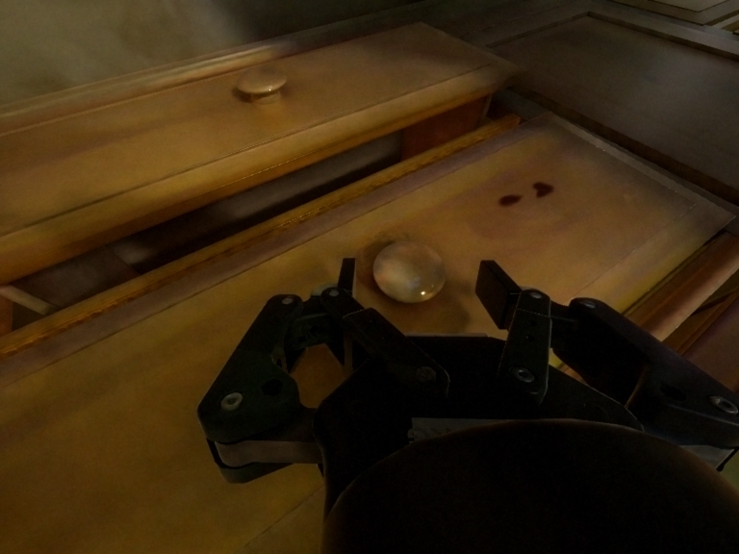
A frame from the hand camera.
distant one of the spot at (x=219, y=93), the spot at (x=144, y=484):
the spot at (x=219, y=93)
depth reading for the spot at (x=137, y=221):
20.3 centimetres
depth margin the spot at (x=435, y=119) over the spot at (x=380, y=49):
8.6 centimetres
the spot at (x=547, y=125)-the spot at (x=233, y=22) closer to camera:
the spot at (x=547, y=125)
the spot at (x=219, y=93) to the spot at (x=233, y=22) straight line:
22.9 centimetres
